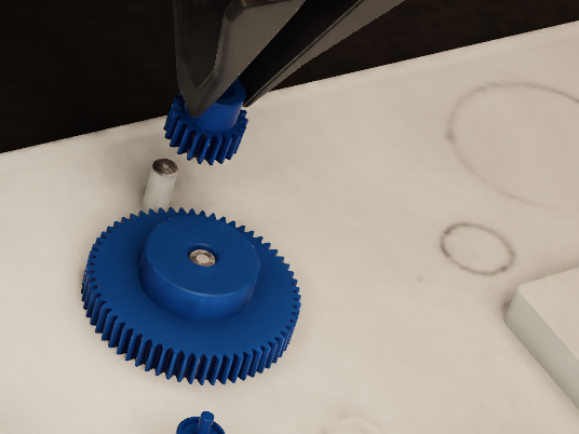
how far the spot at pixel (511,15) from the spot at pixel (62,376)
1. 0.082 m 2. 0.046 m 3. 0.262 m 4. 0.147 m
3.
Estimate how far from the lens the spot at pixel (294,9) is.
1. 0.663 m 2. 0.406 m
1.
Find the depth of the large blue gear at (123,269).
1. 0.387 m 2. 1.387 m 3. 2.627 m 4. 0.732 m
4.
Is the gap between the camera and the spot at pixel (62,376) smaller than 2 m?
1. No 2. Yes
2.
Distance of the spot at pixel (511,15) from the lens?
1. 1.534 m 2. 0.900 m 3. 0.310 m 4. 0.528 m
2.
In this photo, does the spot at pixel (203,425) lie less than 1 m from the point the shot was taken from?
1. No 2. Yes
2.
